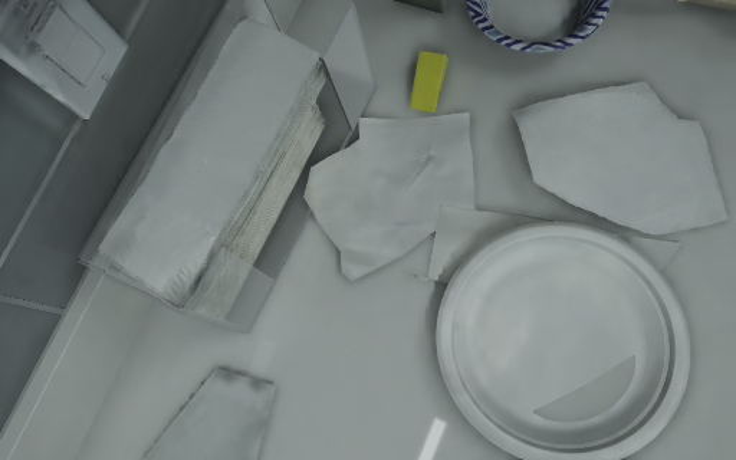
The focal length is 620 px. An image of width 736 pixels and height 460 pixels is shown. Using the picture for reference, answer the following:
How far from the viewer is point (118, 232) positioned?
50.7 cm

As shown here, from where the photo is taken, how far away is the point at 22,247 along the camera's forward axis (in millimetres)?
485

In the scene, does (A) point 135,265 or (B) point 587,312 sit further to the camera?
(B) point 587,312

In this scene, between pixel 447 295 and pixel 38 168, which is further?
pixel 447 295

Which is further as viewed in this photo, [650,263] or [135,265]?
[650,263]

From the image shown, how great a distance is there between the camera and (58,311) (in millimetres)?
552

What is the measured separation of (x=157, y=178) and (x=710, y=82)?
55.3 cm

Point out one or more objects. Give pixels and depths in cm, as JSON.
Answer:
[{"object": "white napkin", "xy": [595, 163], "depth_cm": 62.2}, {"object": "paper towel", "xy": [352, 189], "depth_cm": 65.7}, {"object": "white plate", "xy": [493, 318], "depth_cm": 60.8}]

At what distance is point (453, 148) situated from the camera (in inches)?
25.92

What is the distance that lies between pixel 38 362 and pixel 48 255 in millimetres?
107

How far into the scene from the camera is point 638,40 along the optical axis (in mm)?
664

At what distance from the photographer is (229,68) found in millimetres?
536

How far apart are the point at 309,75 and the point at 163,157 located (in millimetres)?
143

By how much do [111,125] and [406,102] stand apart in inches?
12.05

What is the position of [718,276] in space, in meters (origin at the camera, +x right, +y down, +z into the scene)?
(0.332, 0.044, 0.591)

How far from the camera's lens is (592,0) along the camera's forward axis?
652mm

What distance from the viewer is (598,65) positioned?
0.663m

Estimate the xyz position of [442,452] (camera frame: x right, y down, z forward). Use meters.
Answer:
(0.070, 0.209, 0.585)
